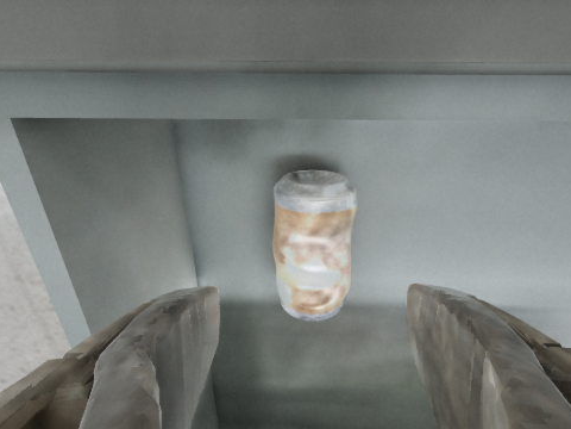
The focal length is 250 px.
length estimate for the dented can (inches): 4.7
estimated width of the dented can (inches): 2.3
